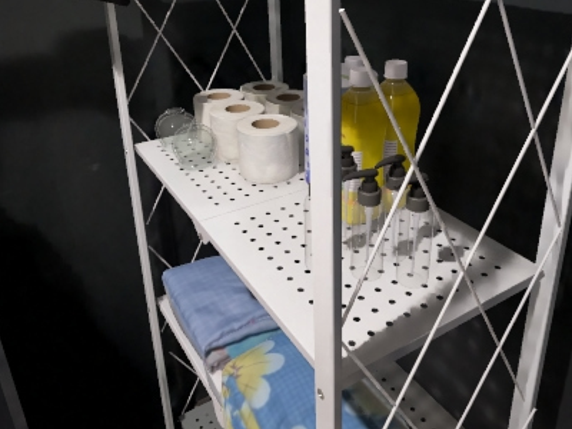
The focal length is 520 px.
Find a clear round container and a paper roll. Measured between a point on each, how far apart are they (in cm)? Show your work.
Clear round container: pixel (196, 146), depth ~ 88.9 cm
Paper roll: pixel (270, 162), depth ~ 84.6 cm
Offset across the image ~ 13.4 cm
Depth offset = 88.9 - 84.6 = 4.3 cm
Distance = sqrt(offset across the image**2 + depth offset**2) = sqrt(13.4**2 + 4.3**2) = 14.1 cm
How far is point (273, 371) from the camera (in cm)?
78.6
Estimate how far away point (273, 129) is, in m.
0.849
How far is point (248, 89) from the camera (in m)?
1.056
